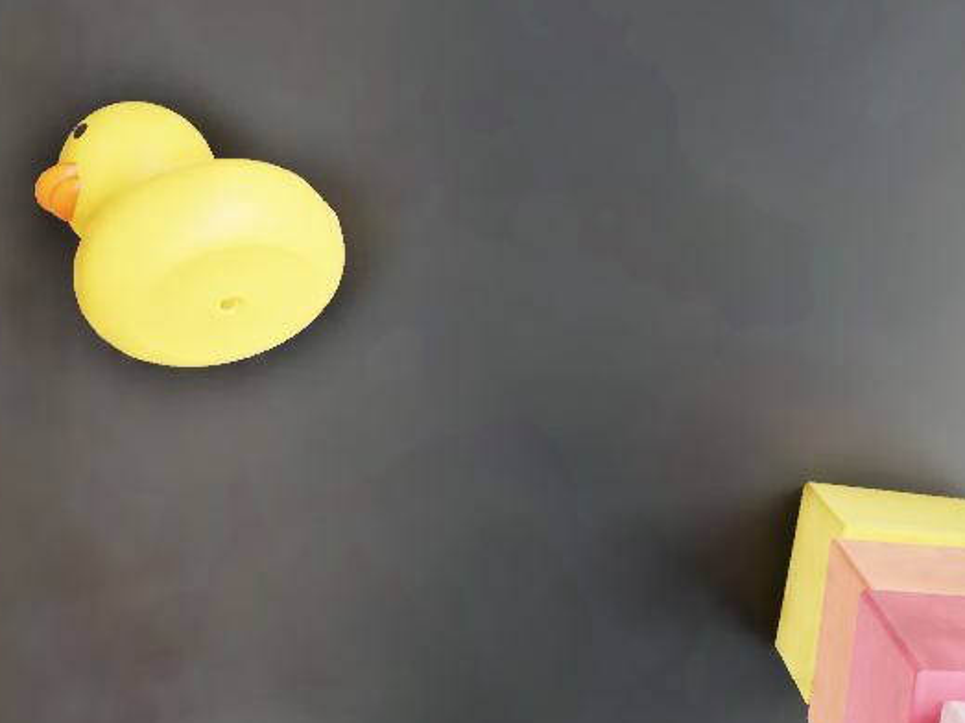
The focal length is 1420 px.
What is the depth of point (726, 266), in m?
0.270
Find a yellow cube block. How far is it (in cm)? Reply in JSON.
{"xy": [823, 508], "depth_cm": 26.1}
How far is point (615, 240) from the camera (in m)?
0.269
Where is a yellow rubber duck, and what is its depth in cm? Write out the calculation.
Pixel: (270, 240)
Endpoints: (40, 176), (315, 317)
Apparent size = √((315 − 40)² + (317 − 176)²) = 309 px
Real size ≈ 5.3 cm
Depth = focal length × real size ÷ apparent size = 1420 × 5.3 ÷ 309 = 24.4 cm
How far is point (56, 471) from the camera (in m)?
0.285
